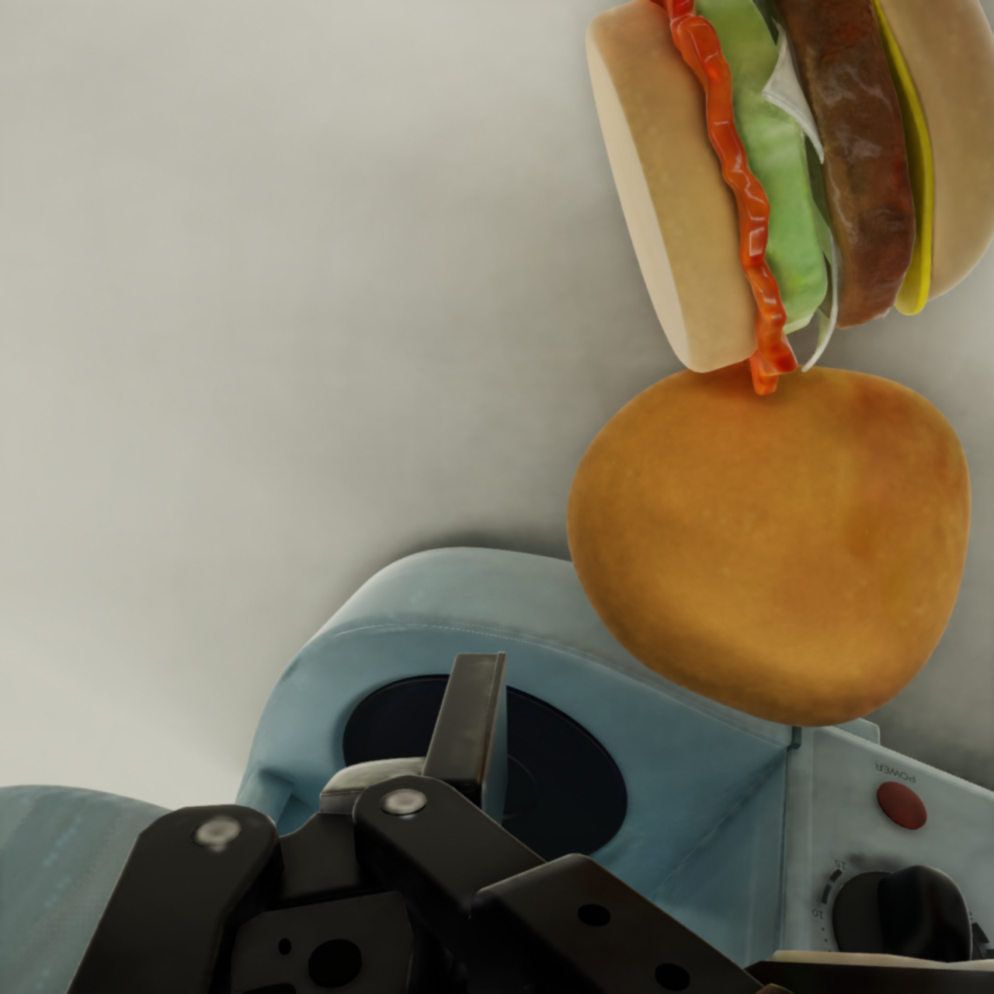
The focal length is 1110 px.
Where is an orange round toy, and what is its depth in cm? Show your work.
Location: (755, 611)
Edge pixels: (566, 511), (963, 568)
Apparent size = √((963 − 566)² + (568 − 511)²) = 401 px
Actual size ≈ 8.0 cm
Depth = focal length × actual size ÷ apparent size = 1110 × 8.0 ÷ 401 = 22.1 cm
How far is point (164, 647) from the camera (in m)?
0.39
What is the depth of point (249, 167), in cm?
27.1
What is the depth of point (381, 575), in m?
0.32
